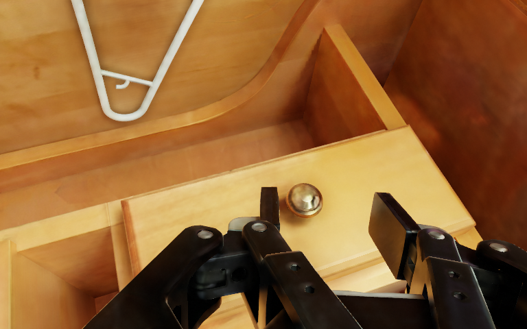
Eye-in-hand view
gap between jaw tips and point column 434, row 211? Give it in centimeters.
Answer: It's 9.7 centimeters.
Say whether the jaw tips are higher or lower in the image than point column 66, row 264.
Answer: In the image, the jaw tips appear higher than point column 66, row 264.
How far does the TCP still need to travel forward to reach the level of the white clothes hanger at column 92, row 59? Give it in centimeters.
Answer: Estimated 16.3 centimeters.
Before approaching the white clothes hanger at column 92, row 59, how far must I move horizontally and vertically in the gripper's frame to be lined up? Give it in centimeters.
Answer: Shift 16.7 centimeters left and 6.0 centimeters up.
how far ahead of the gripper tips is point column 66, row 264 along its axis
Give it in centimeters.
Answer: 6.9 centimeters or so.
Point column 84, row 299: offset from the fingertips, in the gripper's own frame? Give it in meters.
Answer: The gripper should go 0.178 meters left, 0.134 meters down and 0.105 meters forward.
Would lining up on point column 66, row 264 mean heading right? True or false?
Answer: False.
